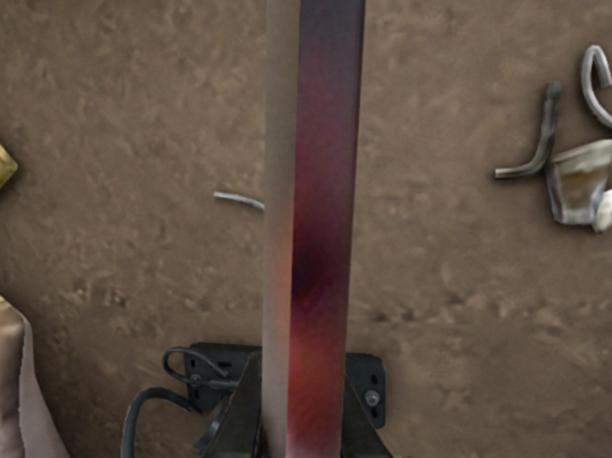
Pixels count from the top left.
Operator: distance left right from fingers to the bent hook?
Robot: right: 21.8 cm
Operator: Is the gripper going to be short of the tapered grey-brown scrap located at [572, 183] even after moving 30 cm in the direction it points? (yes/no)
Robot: no
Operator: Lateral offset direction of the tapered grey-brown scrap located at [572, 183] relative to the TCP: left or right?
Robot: right
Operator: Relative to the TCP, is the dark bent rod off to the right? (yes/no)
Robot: yes
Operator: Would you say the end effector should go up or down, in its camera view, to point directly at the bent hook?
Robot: up
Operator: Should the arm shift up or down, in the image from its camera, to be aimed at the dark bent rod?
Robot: up
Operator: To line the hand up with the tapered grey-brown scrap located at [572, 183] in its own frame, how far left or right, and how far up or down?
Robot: right: 20.7 cm and down: 2.2 cm
